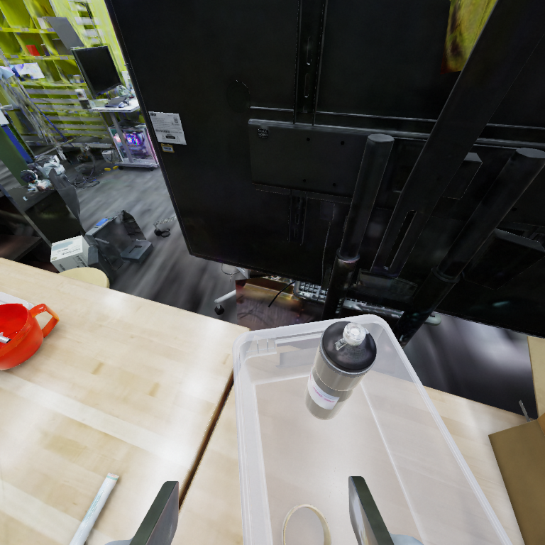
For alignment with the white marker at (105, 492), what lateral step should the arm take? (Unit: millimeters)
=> 255mm to the left
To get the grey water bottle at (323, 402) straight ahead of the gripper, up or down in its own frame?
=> down
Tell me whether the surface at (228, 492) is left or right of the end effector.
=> left
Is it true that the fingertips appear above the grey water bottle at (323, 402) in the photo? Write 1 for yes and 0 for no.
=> 0
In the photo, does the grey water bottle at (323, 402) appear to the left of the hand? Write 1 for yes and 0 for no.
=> 0
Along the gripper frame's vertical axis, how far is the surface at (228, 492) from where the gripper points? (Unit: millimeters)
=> 224mm down
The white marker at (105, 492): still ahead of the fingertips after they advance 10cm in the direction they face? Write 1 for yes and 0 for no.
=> 1
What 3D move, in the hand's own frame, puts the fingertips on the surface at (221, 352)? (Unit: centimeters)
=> 11.1cm to the left, then 4.2cm down, then 42.3cm forward
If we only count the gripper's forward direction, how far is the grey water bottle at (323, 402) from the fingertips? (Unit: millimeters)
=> approximately 258mm
